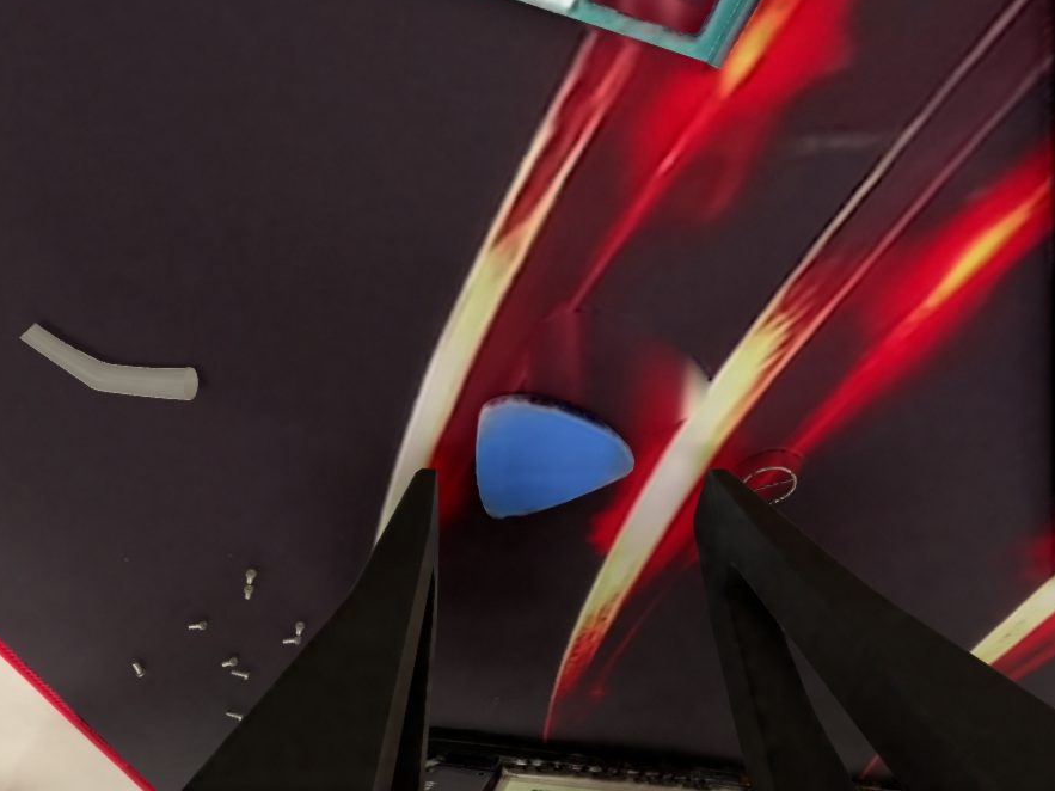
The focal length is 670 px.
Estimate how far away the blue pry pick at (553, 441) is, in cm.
12.2
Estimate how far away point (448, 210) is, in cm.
9.3
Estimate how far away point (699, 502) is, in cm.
11.3
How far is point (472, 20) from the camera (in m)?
0.079
